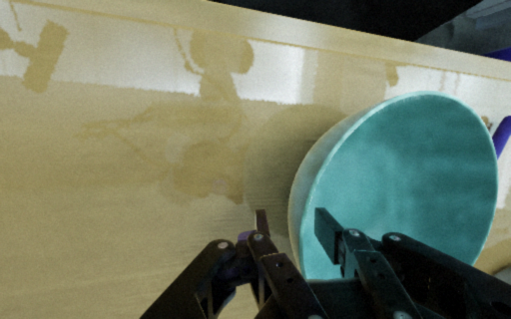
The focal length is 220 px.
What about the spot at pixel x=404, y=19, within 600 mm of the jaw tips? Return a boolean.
True
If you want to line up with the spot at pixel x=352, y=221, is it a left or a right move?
Should be right.
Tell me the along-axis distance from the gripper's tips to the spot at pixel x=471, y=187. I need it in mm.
Approximately 17 mm.
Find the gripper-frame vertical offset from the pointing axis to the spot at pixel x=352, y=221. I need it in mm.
Move the gripper 26 mm down.
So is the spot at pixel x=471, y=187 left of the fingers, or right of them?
Right, judging by the image.
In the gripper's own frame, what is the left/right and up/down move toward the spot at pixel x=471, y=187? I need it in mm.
It's 155 mm right and 17 mm up.
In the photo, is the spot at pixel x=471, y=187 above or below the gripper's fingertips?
The spot at pixel x=471, y=187 appears above the gripper's fingertips in the photo.
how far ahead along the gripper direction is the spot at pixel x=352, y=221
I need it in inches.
Looks like 1.9 in.
